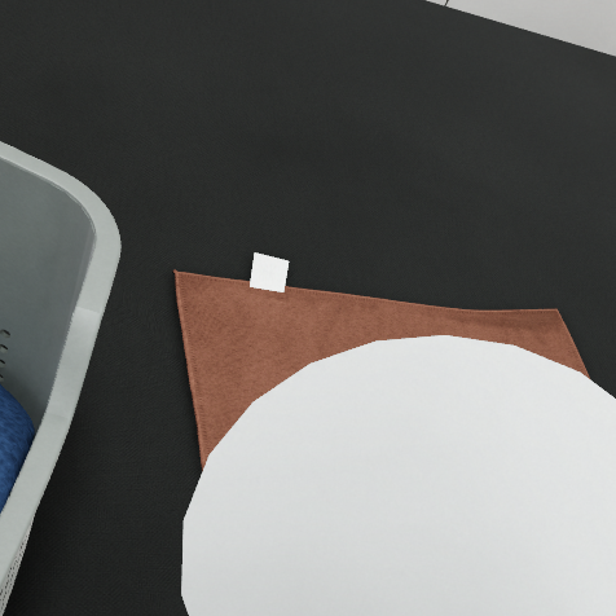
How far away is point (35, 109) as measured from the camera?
737 mm

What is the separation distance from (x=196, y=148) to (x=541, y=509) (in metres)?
0.744

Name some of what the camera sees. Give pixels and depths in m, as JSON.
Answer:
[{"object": "grey perforated laundry basket", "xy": [52, 304], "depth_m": 0.414}]

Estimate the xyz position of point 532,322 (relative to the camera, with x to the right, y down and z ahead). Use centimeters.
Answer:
(19.2, 1.3, 75.5)

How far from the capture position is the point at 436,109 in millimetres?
968

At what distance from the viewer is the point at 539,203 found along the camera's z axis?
35.71 inches

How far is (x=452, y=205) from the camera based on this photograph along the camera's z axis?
84.9 centimetres

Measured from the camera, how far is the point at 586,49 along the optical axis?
48.73 inches

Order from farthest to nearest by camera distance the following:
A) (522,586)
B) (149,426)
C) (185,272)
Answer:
1. (185,272)
2. (149,426)
3. (522,586)

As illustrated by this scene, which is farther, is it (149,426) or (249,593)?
(149,426)

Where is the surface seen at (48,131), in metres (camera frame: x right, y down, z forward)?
(-0.193, -0.129, 0.724)

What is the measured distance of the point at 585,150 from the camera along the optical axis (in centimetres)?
102.7

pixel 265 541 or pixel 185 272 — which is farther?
pixel 185 272

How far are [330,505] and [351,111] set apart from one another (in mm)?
875

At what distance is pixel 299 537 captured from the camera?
5.0cm

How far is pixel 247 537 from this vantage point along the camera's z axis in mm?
50

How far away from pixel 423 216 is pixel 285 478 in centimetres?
77.8

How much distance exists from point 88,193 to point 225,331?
0.847 feet
